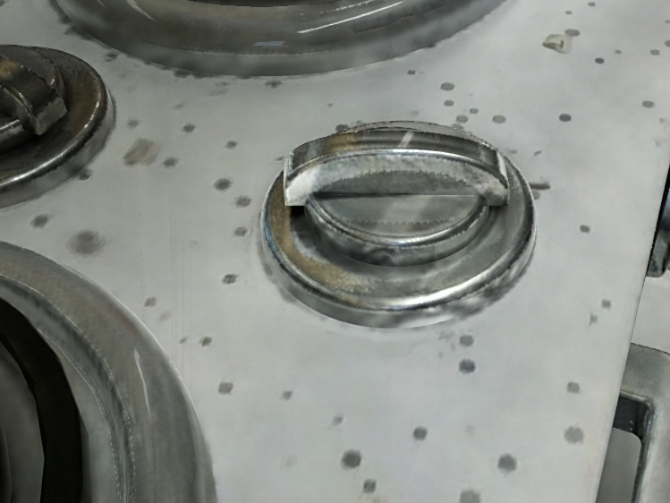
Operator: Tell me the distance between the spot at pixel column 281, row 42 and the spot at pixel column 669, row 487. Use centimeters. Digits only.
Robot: 17.5
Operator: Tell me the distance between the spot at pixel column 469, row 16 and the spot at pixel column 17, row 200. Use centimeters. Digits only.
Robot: 11.3
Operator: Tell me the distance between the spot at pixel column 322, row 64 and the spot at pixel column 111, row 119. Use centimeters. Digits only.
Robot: 4.9
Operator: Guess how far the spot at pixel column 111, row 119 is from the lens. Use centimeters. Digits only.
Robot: 22.0
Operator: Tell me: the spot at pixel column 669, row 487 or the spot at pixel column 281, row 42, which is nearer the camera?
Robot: spot at pixel column 281, row 42
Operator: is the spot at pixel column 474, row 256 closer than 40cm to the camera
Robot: Yes
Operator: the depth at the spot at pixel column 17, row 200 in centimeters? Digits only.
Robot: 20.4
